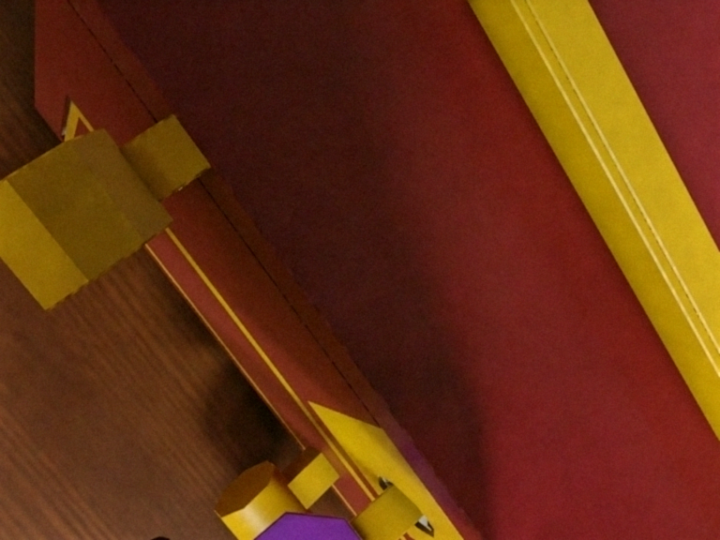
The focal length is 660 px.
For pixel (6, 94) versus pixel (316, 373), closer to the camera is pixel (316, 373).
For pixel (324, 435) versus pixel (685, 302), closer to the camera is pixel (685, 302).
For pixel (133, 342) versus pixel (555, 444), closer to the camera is pixel (555, 444).
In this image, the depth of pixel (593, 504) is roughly 110 mm.
